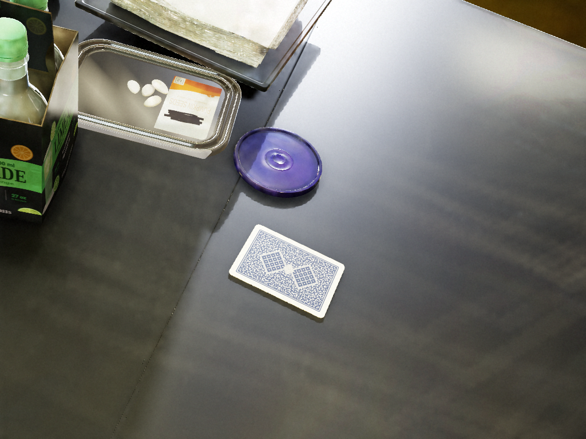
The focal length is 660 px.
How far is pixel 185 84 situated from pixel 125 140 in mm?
101

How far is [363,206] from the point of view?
0.644 m

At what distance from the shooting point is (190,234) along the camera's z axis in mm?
570

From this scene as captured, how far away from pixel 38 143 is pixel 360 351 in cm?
29.7

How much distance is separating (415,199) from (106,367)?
348 mm

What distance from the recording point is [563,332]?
0.608 metres

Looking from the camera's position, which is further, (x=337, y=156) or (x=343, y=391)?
(x=337, y=156)

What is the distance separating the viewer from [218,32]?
2.149 feet

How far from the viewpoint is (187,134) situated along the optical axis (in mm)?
638

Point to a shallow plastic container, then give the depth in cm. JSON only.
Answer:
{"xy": [196, 100], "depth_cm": 67.0}

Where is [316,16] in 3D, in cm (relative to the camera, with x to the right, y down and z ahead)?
(2.7, -23.5, 75.9)

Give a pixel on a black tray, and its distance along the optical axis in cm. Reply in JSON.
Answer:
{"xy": [260, 76], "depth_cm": 66.6}

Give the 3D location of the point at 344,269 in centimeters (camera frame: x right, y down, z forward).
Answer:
(4.6, 4.5, 58.9)

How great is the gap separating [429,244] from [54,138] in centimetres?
35.2

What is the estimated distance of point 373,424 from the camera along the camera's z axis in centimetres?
50.2

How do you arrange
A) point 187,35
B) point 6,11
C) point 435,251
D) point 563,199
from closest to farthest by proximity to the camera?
point 6,11, point 435,251, point 187,35, point 563,199

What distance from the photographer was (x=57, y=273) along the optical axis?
1.687ft

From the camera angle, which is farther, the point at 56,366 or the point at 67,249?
the point at 67,249

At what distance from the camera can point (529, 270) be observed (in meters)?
0.646

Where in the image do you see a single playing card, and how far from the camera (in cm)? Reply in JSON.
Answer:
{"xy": [278, 272], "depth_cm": 56.6}

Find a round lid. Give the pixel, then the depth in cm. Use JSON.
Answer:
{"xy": [258, 165], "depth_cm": 63.4}
